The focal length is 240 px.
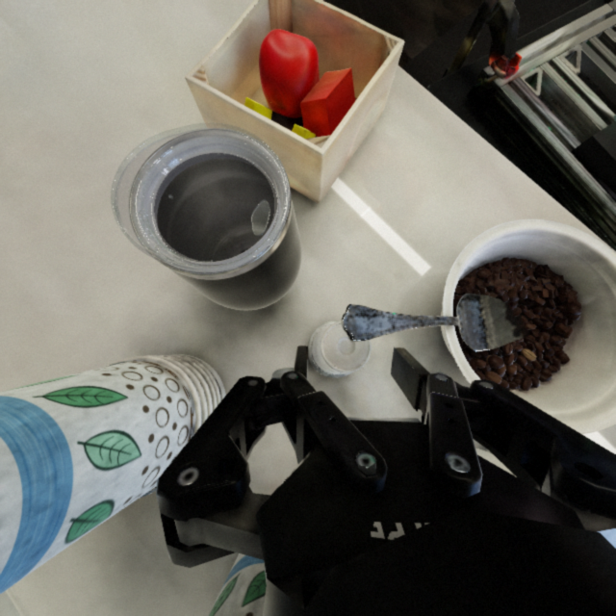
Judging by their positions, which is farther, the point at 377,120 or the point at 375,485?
the point at 377,120

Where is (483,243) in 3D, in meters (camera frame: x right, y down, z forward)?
(0.134, -0.049, 0.181)

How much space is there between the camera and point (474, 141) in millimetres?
260

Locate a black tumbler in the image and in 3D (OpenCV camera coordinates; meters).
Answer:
(266,281), at (-0.025, -0.016, 0.141)

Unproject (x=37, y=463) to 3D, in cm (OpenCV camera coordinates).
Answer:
(-8.7, 5.0, 7.6)

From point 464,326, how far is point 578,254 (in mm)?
108

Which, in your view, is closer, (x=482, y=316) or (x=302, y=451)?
(x=302, y=451)

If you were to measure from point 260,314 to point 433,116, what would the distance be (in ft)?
0.951

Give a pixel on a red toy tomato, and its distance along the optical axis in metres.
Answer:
(293, 61), 0.200 metres

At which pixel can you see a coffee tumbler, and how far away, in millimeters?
[223, 206], 124 millimeters

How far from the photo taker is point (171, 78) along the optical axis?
0.267m

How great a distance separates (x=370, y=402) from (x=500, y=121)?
46.5 centimetres

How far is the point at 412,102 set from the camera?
0.267 metres

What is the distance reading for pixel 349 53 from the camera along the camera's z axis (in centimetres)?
22.8

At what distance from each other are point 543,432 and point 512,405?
1.3cm

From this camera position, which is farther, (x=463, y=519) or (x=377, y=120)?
(x=377, y=120)

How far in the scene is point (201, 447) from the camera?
7.6 cm

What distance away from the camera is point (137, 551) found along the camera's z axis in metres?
0.191

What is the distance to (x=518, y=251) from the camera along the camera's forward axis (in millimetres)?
203

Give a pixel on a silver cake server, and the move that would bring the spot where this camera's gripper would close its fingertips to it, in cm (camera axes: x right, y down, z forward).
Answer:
(360, 321), offset (-0.2, -2.8, -4.7)

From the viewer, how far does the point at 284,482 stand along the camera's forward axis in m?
0.068
